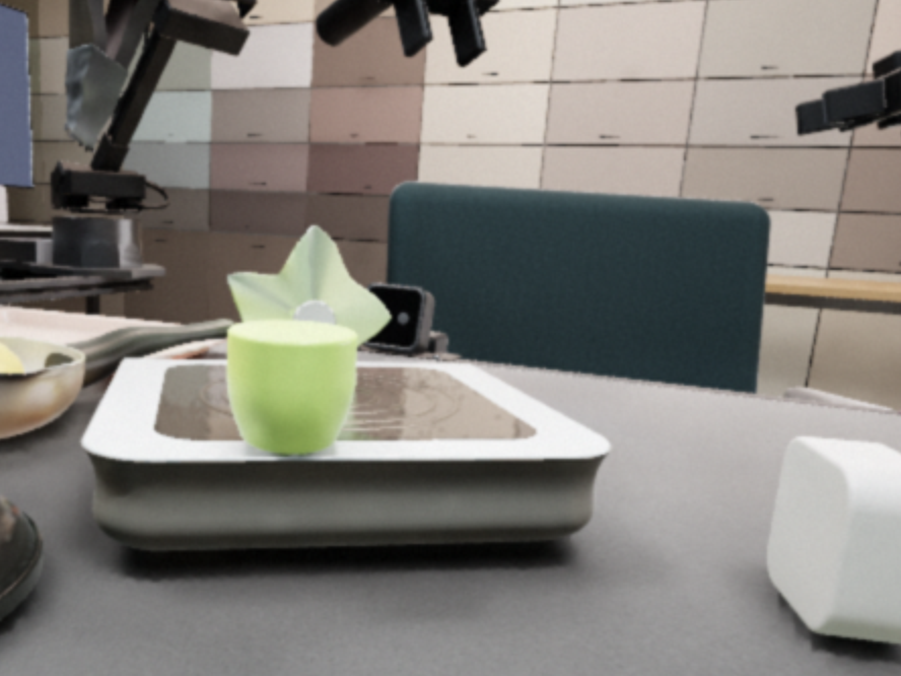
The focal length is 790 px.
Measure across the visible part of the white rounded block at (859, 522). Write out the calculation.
Real size: about 4.9 cm
Edges: (839, 635), (874, 442)
Size in pixels = sqrt((874 - 839)^2 + (635 - 442)^2) = 196 px
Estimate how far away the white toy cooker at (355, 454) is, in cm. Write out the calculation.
Real size: about 13.7 cm
Edges: (89, 454), (606, 454)
Size in pixels = 606 - 89 = 517 px
Distance = focal length * real size / size in pixels = 790 * 13.7 / 517 = 20.9 cm
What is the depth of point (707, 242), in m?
1.014
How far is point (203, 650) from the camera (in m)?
0.176
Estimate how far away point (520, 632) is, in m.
0.190
